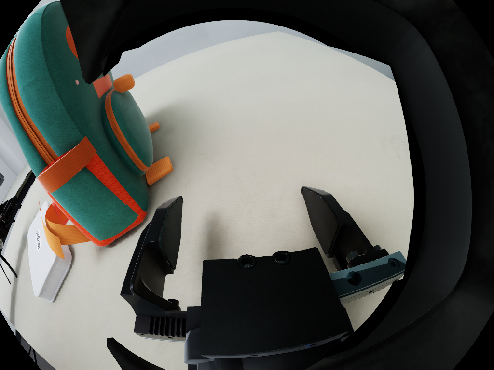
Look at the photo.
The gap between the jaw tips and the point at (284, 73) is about 297 millimetres.
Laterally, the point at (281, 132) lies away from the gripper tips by 53 millimetres to the right.
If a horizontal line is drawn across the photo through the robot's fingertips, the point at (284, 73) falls above it.
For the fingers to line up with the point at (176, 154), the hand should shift 72 millimetres to the left.
